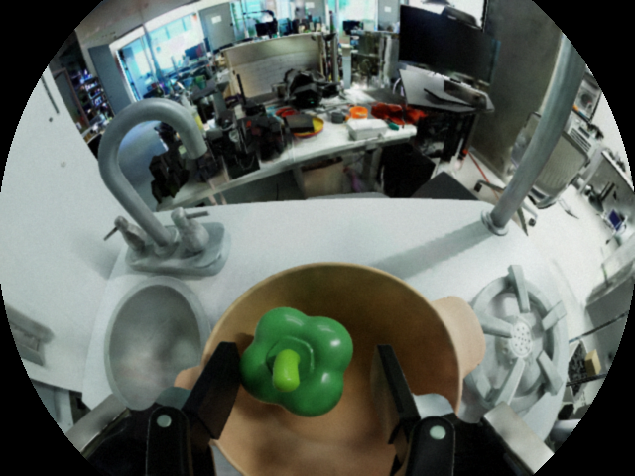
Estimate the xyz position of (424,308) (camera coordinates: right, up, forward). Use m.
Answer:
(0.051, -0.034, 0.093)

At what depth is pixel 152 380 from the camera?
0.174m

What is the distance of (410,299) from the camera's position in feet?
0.325

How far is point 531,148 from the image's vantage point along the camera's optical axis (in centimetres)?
12.3

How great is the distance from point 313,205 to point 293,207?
22 millimetres

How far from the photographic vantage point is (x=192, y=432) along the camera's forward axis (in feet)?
0.125

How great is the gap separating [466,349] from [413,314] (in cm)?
3.5

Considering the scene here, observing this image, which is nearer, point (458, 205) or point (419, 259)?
point (419, 259)

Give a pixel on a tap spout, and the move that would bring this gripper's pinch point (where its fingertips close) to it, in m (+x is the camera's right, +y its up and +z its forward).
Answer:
[154, 113], offset (-0.123, 0.149, 0.034)

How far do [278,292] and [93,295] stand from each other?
0.939 ft

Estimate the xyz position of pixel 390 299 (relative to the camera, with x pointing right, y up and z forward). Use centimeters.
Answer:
(3.9, -3.3, 11.1)

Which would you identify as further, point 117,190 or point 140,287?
point 140,287

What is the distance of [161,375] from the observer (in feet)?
0.614

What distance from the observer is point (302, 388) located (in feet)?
0.220

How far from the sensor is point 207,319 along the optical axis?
173mm

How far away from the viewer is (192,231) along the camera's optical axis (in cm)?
18.1

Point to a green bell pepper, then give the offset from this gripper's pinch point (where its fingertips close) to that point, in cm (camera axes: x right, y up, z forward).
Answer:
(270, 372), offset (-1.3, 0.0, -1.3)

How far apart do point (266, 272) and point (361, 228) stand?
10.3 centimetres

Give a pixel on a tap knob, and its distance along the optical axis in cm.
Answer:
(195,232), 18.4 cm
